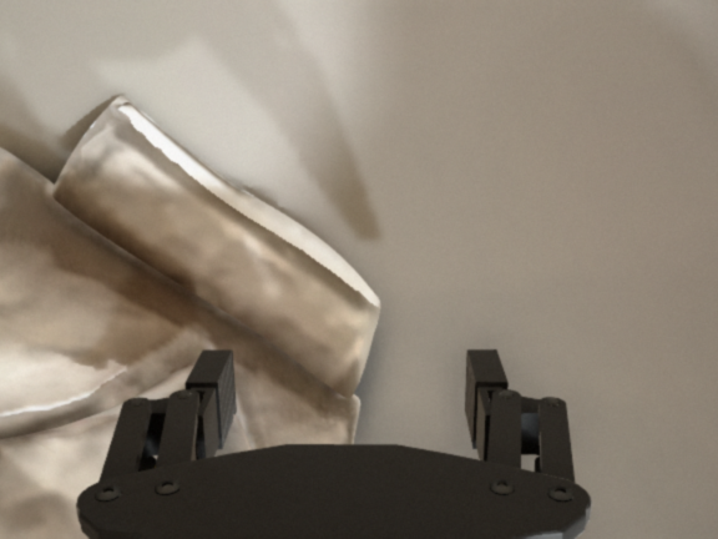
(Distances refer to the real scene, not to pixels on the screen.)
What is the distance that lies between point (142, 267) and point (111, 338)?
0.025 metres

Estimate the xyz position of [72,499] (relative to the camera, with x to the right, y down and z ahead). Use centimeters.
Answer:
(-7.4, 5.9, 20.5)

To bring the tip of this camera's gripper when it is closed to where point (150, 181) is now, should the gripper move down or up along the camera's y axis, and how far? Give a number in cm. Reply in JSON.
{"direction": "up", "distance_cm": 5.8}

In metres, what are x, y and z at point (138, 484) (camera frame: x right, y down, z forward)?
(-0.040, 0.039, 0.143)

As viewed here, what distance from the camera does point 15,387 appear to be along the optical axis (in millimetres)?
221

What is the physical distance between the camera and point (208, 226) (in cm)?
24.8

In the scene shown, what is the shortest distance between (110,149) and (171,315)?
0.063 metres

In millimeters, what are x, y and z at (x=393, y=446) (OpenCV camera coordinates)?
(7, 35, 154)

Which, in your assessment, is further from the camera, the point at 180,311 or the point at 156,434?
the point at 180,311

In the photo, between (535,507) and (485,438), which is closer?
(535,507)

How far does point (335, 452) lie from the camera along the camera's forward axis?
152 mm

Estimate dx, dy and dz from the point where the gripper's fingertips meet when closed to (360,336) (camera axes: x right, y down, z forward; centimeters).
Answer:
(0.3, -1.0, 2.9)

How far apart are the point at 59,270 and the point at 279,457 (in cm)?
11.9

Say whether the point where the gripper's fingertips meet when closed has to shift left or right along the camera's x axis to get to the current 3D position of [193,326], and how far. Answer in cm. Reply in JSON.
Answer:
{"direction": "left", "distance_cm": 4.6}

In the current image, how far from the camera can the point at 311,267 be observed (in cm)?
24.7

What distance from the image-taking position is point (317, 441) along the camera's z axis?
221 mm

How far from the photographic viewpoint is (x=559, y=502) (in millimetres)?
136

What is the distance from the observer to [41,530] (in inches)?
8.10

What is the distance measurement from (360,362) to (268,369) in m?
0.027

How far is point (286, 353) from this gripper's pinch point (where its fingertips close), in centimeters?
3.2

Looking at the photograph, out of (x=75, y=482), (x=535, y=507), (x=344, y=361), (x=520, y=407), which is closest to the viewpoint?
(x=535, y=507)

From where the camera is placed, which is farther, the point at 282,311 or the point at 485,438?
the point at 282,311

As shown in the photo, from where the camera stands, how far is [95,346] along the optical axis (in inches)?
8.84

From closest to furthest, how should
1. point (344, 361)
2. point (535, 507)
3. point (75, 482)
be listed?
1. point (535, 507)
2. point (75, 482)
3. point (344, 361)

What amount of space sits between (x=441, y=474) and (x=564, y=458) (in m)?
0.027

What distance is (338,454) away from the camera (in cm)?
15.1

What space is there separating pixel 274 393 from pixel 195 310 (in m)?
0.036
